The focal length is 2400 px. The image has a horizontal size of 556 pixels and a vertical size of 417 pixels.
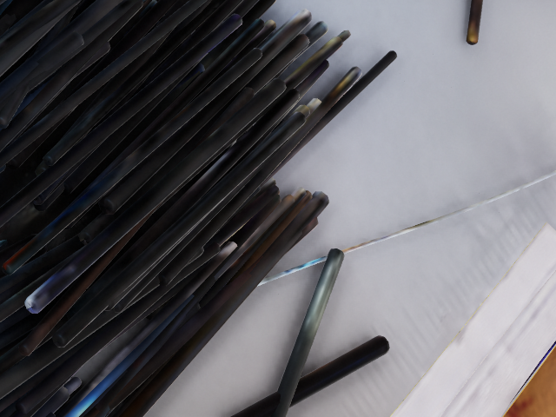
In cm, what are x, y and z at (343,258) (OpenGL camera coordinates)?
(1.6, -1.2, -56.9)

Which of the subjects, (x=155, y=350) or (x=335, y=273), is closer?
(x=155, y=350)

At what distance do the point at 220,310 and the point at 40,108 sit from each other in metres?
0.067

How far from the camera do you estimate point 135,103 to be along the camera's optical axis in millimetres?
519

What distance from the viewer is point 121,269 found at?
510 millimetres

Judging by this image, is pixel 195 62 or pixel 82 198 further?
pixel 195 62

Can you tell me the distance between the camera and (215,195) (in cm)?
52.6

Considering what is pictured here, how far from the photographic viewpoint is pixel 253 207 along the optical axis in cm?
55.4

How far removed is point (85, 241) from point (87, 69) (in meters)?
0.044

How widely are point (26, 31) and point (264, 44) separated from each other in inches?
3.16

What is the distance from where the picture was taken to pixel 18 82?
49.8cm

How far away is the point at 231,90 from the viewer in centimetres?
54.9

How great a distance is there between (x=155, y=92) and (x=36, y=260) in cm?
5.0

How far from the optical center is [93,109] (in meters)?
0.515

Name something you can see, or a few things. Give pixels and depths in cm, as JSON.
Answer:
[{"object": "white paper strip", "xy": [495, 342], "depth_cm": 60.3}, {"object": "thin black rod", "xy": [103, 296], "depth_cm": 49.6}]

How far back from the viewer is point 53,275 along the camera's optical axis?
490mm

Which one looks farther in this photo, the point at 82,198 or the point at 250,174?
the point at 250,174

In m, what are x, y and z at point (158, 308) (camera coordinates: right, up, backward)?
(-0.026, -0.022, -0.528)
